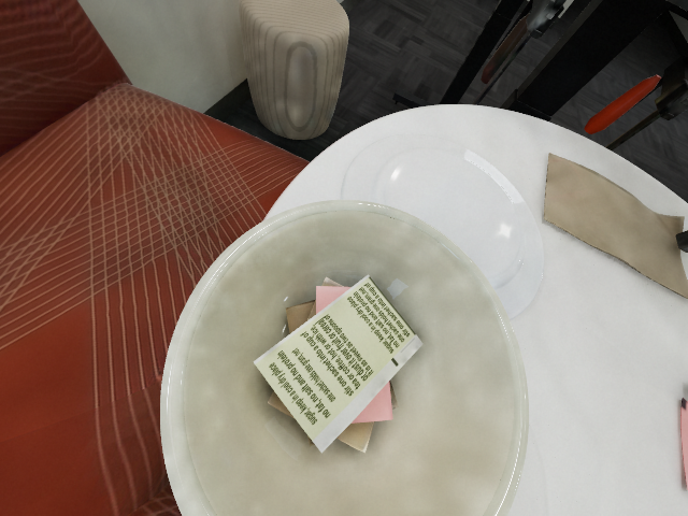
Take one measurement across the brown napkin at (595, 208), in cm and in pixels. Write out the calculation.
Real size ~ 16.5 cm
Endpoints: (546, 181), (680, 255)
Apparent size = sqrt((680 - 546)**2 + (255 - 181)**2) = 153 px
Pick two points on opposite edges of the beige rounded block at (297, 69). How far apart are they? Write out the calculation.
Real size ~ 39.9 cm
Endpoints: (246, 69), (343, 69)
Apparent size = 343 - 246 = 97 px
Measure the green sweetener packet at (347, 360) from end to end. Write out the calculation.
Real size ~ 6.7 cm
Endpoints: (287, 407), (403, 318)
Apparent size = sqrt((403 - 287)**2 + (407 - 318)**2) = 146 px
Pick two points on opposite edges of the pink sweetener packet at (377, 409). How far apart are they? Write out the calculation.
Real size ~ 1.1 cm
Endpoints: (369, 402), (389, 420)
Apparent size = sqrt((389 - 369)**2 + (420 - 402)**2) = 27 px
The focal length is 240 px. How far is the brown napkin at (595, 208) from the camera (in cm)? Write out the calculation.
Depth = focal length * real size / apparent size = 240 * 16.5 / 153 = 25.9 cm
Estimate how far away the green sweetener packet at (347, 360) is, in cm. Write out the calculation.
Depth = focal length * real size / apparent size = 240 * 6.7 / 146 = 11.0 cm
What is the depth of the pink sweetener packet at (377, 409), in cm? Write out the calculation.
Depth = focal length * real size / apparent size = 240 * 1.1 / 27 = 9.8 cm
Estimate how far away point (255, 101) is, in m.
1.074
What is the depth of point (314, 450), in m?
0.108
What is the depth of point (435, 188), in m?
0.200
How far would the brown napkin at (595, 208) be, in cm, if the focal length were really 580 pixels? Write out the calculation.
Depth = focal length * real size / apparent size = 580 * 16.5 / 153 = 62.5 cm
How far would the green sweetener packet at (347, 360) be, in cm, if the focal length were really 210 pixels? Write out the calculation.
Depth = focal length * real size / apparent size = 210 * 6.7 / 146 = 9.6 cm
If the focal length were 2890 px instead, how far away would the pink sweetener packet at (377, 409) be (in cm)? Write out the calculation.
Depth = focal length * real size / apparent size = 2890 * 1.1 / 27 = 117.7 cm
